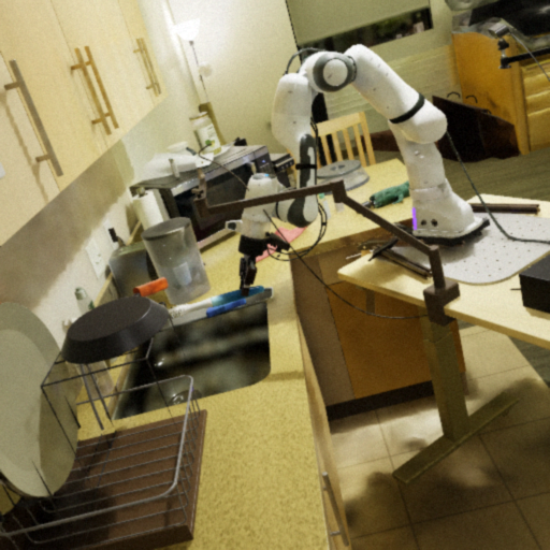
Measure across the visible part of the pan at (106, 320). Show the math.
Actual span: about 21.4 cm
Edge pixels: (61, 355), (160, 305)
Span in pixels = sqrt((160 - 61)^2 + (355 - 305)^2) = 111 px
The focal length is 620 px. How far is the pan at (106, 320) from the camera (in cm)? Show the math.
Depth = focal length * actual span / span in pixels = 620 * 21.4 / 111 = 119.5 cm
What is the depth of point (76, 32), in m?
1.553
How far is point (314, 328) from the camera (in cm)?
243.2
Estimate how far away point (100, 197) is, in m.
2.415
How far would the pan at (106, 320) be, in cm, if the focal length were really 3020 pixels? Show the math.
Depth = focal length * actual span / span in pixels = 3020 * 21.4 / 111 = 582.2 cm
